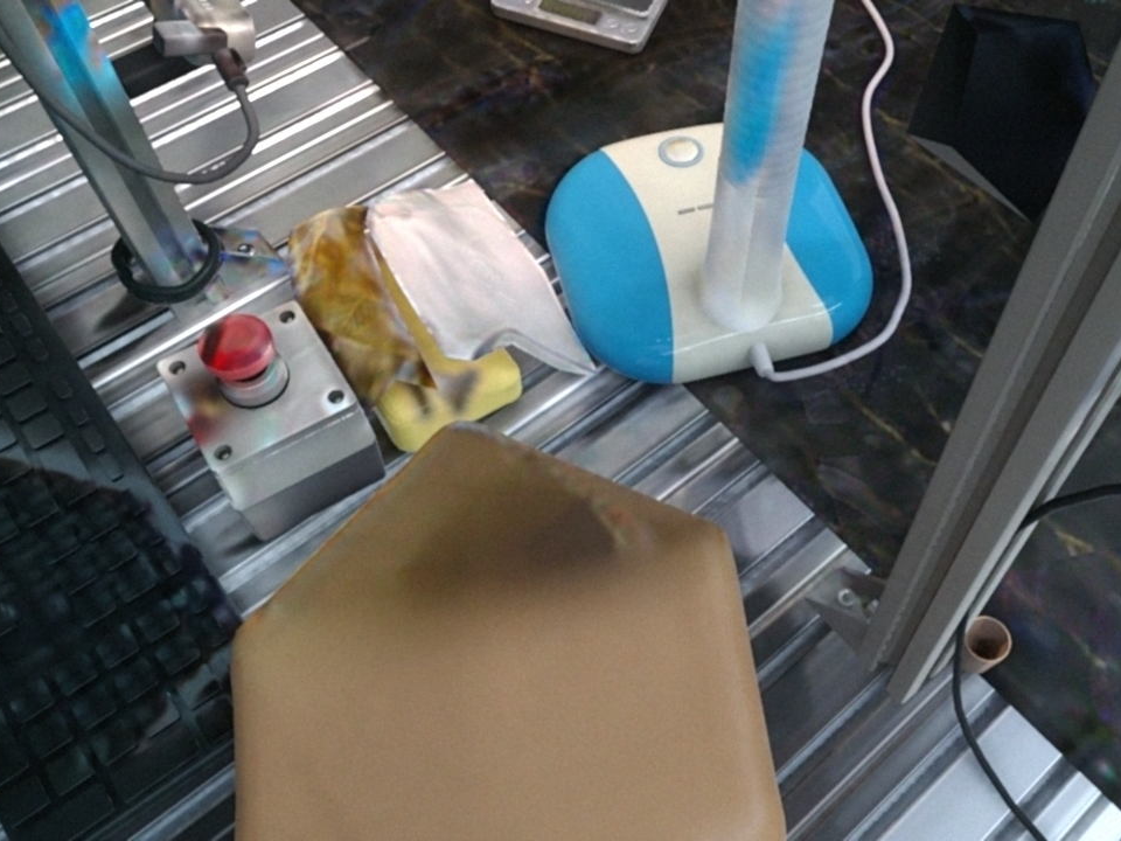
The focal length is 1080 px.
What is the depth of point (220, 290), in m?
0.589
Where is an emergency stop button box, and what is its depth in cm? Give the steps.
Location: (308, 415)
Edge pixels: (201, 451), (343, 376)
Size in pixels = √((343 - 201)² + (451 - 376)²) = 161 px
Real size ≈ 6.7 cm
Depth = focal length × real size / size in pixels = 1080 × 6.7 / 161 = 44.9 cm
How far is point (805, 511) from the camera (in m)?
0.552
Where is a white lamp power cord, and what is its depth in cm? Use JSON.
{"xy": [817, 370], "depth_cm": 55.7}
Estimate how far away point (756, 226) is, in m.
0.506
